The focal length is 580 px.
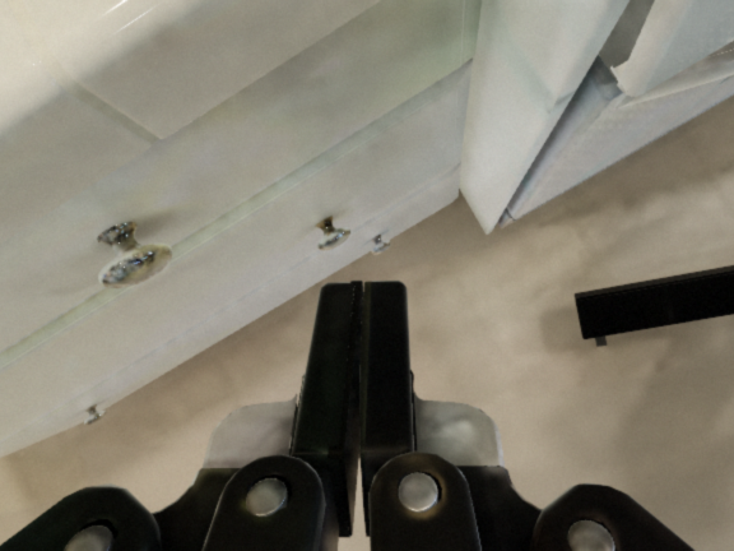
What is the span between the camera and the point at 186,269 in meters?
0.38

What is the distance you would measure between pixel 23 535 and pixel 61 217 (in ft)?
0.56

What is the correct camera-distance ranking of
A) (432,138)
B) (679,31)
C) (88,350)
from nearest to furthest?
(679,31) → (432,138) → (88,350)

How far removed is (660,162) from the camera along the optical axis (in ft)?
3.11

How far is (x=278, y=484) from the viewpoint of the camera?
0.220 ft

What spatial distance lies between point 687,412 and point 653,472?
11.7cm

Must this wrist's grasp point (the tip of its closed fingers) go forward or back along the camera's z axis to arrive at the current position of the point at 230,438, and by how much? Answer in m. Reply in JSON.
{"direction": "back", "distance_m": 0.029}

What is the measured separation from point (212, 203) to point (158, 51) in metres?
0.18

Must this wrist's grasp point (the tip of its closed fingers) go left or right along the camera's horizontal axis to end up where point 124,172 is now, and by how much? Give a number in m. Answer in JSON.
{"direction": "left", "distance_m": 0.084}

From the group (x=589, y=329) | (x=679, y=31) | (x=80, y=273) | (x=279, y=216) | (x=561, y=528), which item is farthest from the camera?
(x=589, y=329)

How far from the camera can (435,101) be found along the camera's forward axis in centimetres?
32.5

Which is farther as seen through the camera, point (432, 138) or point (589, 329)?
point (589, 329)

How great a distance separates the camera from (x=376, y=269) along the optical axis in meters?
1.02

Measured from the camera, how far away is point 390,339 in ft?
0.29

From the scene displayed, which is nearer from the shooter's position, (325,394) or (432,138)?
(325,394)

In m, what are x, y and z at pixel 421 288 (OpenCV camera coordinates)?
(0.095, 0.023, 1.010)

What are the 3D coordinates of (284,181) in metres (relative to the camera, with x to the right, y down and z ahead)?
(-0.046, -0.052, 0.327)

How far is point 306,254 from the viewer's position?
603mm

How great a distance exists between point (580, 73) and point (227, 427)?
0.647 ft

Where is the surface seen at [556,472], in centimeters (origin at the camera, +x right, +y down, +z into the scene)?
(32.7, 34.0, 98.2)

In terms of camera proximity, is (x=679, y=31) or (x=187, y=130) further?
(x=187, y=130)

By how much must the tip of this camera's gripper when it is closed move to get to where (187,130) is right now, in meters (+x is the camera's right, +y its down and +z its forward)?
(-0.061, -0.058, 0.091)

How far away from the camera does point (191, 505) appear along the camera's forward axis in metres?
0.07

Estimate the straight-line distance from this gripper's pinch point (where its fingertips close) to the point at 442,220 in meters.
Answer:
0.91

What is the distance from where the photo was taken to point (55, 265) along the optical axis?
0.25m

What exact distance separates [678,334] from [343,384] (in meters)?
1.02

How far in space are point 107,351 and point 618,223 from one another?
31.72 inches
